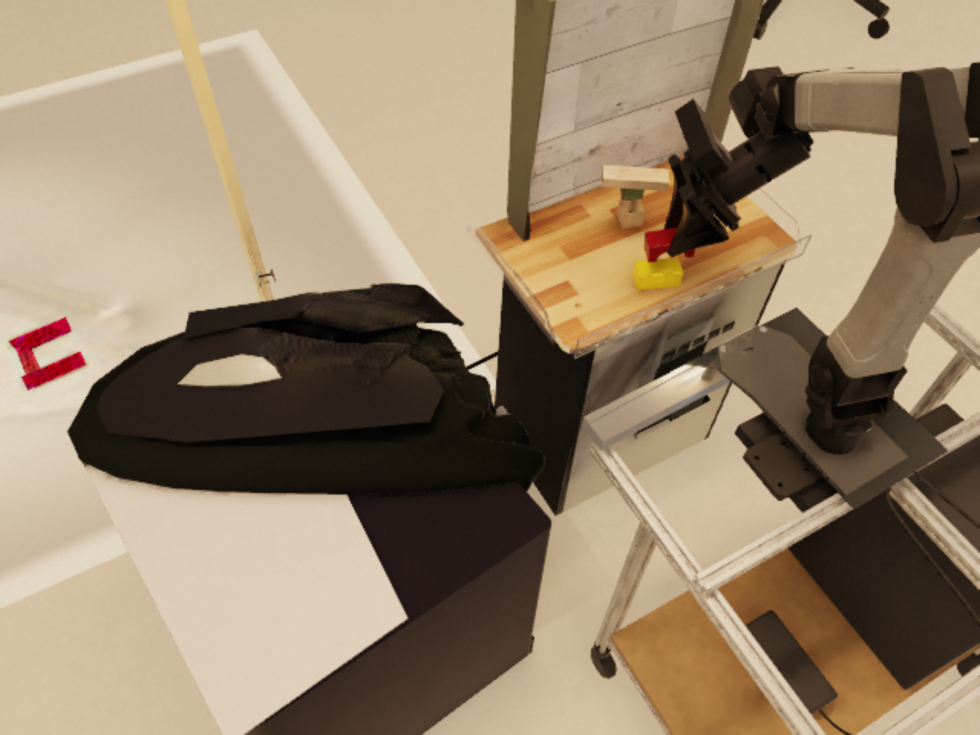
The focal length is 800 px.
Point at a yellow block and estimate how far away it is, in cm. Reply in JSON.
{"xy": [653, 277], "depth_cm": 107.9}
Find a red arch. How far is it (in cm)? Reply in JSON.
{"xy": [654, 241], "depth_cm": 104.1}
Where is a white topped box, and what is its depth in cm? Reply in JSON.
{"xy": [369, 587], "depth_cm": 89.1}
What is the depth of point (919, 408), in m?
1.178
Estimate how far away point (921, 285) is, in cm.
72.8
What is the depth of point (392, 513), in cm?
94.9
